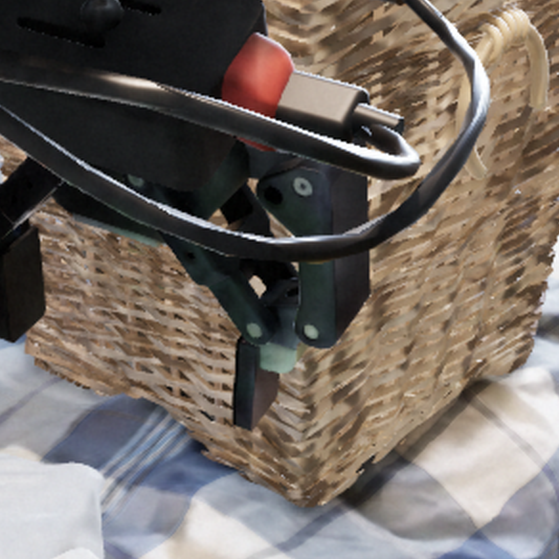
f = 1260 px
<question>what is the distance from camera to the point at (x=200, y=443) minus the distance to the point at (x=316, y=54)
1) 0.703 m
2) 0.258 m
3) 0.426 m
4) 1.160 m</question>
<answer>2)</answer>
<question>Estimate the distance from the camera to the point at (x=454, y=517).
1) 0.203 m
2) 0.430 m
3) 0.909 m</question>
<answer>3)</answer>
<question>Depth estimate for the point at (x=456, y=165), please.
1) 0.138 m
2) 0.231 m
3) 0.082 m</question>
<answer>2)</answer>
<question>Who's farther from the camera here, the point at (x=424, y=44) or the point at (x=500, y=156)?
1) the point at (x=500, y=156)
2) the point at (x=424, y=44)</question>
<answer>1)</answer>
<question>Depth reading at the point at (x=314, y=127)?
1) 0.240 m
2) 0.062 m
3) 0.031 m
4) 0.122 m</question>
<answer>1)</answer>
